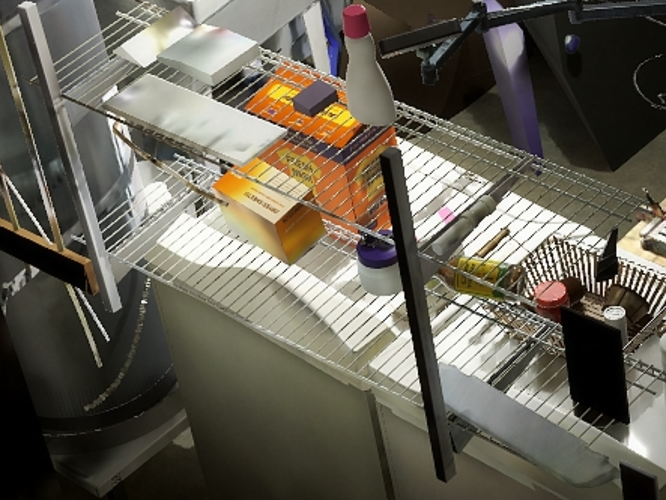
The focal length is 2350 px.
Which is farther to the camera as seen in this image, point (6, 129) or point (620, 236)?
point (620, 236)

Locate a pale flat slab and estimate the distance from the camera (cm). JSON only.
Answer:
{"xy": [197, 50], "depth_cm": 430.8}

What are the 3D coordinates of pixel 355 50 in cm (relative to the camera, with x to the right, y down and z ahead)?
(3.8, -34.1, 401.0)

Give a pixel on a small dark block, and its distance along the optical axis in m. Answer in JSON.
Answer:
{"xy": [317, 101], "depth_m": 4.138}

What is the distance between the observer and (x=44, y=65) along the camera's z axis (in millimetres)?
4250

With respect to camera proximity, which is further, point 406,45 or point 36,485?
point 36,485

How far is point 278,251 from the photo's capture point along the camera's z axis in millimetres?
4422

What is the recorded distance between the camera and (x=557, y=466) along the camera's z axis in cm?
390.0

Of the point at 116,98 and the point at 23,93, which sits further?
the point at 23,93

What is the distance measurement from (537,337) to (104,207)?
48.51 inches

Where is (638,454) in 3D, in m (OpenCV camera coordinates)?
(0.546, 0.366, 4.197)

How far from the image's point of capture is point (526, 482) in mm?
4377

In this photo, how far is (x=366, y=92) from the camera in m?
4.048

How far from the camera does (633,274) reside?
4625 mm

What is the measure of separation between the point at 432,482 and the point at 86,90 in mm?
1039

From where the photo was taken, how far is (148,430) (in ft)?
17.516

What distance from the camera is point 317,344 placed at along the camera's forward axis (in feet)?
15.295

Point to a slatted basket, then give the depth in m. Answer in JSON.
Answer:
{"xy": [654, 326], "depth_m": 4.578}

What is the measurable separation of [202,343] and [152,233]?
49.5 centimetres

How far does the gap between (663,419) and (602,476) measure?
581mm
